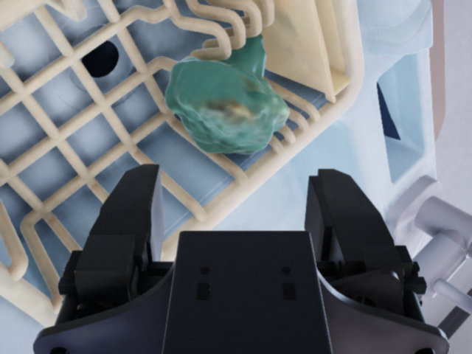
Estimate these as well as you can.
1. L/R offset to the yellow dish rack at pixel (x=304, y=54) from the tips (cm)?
Right 3 centimetres
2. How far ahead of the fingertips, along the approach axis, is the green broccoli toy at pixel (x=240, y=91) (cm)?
4 centimetres
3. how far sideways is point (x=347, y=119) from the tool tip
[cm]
Right 6 centimetres
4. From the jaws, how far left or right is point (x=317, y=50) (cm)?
Right 3 centimetres
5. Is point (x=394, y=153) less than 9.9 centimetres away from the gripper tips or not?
Nope
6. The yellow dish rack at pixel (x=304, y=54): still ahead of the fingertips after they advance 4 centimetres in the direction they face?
Yep
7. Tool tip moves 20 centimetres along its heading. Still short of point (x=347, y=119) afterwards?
Nope
